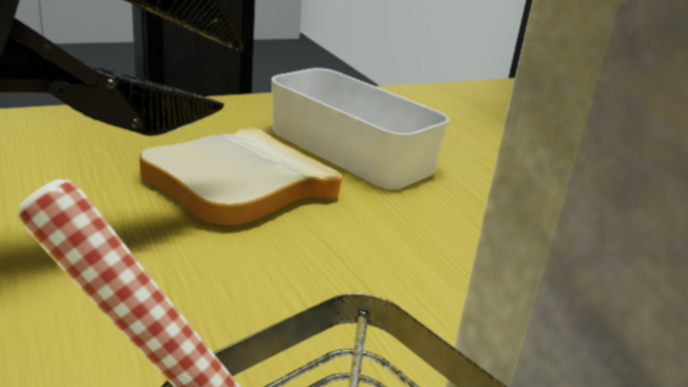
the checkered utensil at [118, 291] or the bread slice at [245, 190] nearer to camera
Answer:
the checkered utensil
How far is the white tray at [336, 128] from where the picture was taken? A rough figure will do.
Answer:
about 49 cm
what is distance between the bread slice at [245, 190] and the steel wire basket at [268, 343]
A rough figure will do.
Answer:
about 25 cm
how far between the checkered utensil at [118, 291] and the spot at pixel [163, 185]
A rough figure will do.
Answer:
about 31 cm
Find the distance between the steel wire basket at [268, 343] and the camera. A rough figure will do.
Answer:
about 17 cm
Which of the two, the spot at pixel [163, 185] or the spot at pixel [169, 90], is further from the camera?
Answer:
the spot at pixel [163, 185]
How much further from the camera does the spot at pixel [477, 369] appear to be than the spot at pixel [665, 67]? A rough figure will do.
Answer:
about 3 cm
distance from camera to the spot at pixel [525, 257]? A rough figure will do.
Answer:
about 18 cm
